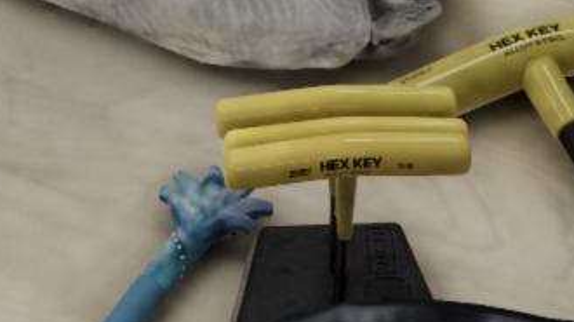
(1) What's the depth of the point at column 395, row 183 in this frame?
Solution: Approximately 1.24 metres.
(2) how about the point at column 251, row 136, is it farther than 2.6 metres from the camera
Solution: No
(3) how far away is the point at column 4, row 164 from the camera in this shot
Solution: Close to 1.24 metres.
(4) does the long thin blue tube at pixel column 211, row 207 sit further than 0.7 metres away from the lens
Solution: Yes
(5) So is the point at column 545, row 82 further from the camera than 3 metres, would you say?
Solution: No
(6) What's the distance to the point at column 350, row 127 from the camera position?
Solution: Maybe 1.09 metres.
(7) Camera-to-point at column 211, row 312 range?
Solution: Approximately 1.20 metres.
